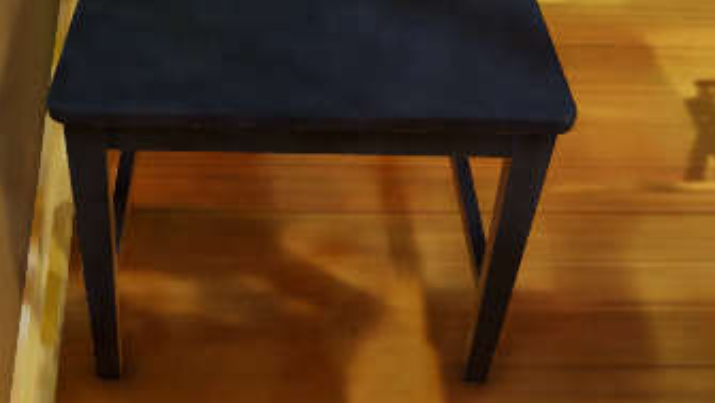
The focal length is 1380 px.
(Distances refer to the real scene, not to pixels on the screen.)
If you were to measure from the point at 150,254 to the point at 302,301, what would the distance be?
203mm

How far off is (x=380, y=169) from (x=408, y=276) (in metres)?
0.19

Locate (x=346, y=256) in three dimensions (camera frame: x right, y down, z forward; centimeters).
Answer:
(-1.4, 7.1, 176.4)

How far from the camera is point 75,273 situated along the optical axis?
1.71 metres

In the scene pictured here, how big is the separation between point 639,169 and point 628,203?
0.07 metres

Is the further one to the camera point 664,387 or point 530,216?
point 664,387

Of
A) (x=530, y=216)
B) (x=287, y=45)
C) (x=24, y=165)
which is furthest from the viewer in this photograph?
(x=24, y=165)

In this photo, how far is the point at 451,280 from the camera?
175.1cm

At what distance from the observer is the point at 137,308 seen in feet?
5.52

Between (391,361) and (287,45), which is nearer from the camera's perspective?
(287,45)

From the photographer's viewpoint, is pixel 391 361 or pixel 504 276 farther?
pixel 391 361

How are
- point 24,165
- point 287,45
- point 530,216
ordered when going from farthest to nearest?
point 24,165, point 530,216, point 287,45

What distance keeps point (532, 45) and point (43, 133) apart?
0.69m

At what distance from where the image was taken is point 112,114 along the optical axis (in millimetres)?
1260

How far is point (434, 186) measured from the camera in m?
1.86

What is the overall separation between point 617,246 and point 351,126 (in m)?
0.64

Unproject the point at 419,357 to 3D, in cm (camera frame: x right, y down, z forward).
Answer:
(7.4, 18.7, 166.8)

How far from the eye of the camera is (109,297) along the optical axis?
1.49 meters

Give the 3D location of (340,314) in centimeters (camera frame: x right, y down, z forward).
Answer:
(-2.1, 13.9, 170.2)

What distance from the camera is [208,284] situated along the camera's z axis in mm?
1716

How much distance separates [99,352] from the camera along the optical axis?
157.0 centimetres

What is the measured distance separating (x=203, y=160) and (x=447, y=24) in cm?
58.0

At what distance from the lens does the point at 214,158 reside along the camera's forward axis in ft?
6.10
